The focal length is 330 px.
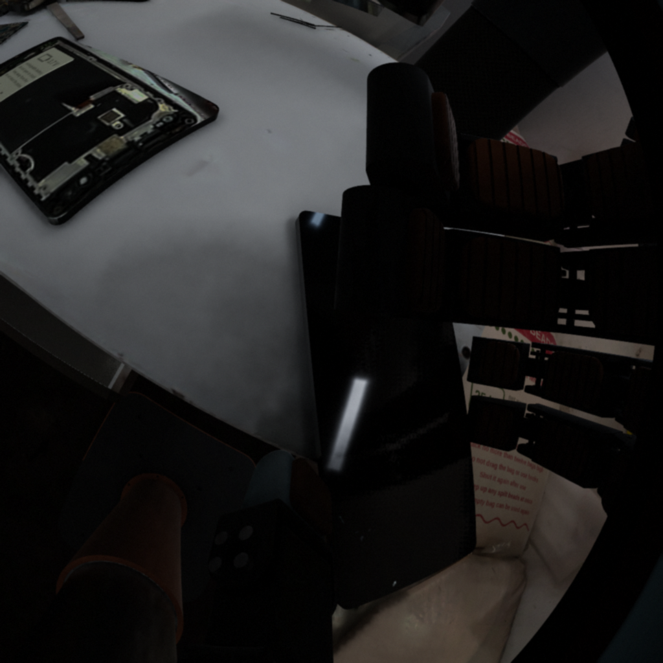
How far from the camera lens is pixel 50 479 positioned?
2.508 feet

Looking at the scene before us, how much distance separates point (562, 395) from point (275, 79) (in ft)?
0.694

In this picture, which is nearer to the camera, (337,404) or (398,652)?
(337,404)

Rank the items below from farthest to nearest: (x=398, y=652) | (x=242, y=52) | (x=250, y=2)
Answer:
(x=398, y=652)
(x=250, y=2)
(x=242, y=52)

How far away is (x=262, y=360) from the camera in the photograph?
0.340 ft

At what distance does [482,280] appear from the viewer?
0.063m

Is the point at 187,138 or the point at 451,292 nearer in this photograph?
the point at 451,292

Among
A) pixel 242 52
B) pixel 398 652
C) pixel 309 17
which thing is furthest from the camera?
pixel 398 652

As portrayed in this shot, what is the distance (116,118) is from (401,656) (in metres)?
0.953

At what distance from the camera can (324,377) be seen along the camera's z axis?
0.344 ft

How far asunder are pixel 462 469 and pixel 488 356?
0.049 m

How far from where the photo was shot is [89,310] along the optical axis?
8.3 centimetres

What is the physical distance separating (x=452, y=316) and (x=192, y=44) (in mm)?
216

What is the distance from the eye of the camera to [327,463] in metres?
0.097

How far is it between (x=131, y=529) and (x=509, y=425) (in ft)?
1.562

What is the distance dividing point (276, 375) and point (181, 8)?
27.9 centimetres

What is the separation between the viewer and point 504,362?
0.117 meters

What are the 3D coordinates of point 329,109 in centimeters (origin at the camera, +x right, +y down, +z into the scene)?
(-0.1, -12.8, 15.8)

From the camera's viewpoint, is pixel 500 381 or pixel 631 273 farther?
pixel 500 381

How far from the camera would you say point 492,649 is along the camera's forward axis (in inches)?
21.47

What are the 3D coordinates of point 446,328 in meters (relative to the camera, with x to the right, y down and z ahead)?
(0.051, -0.001, 0.138)

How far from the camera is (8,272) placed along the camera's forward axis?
0.230ft

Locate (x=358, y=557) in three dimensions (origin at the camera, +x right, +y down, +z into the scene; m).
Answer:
(0.009, 0.076, 0.091)
